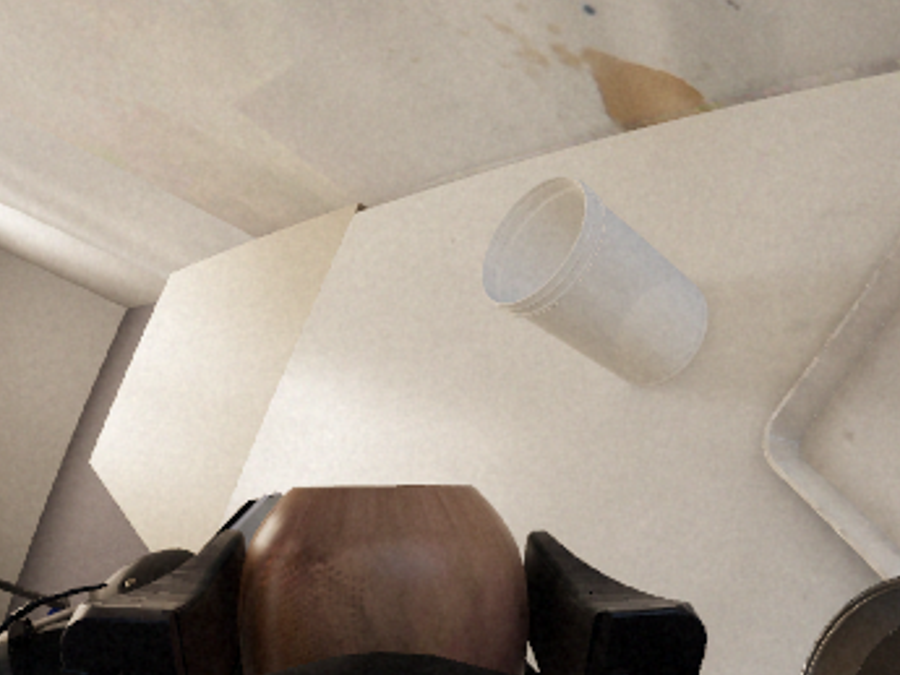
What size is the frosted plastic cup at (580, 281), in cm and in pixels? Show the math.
Actual size ≈ 16.6 cm
Edge pixels: (506, 213), (679, 372)
Size in the image = √((679 − 506)² + (372 − 213)²) = 235 px
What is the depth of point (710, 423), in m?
0.473
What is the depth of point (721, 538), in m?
0.432
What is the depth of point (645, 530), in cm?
48.6
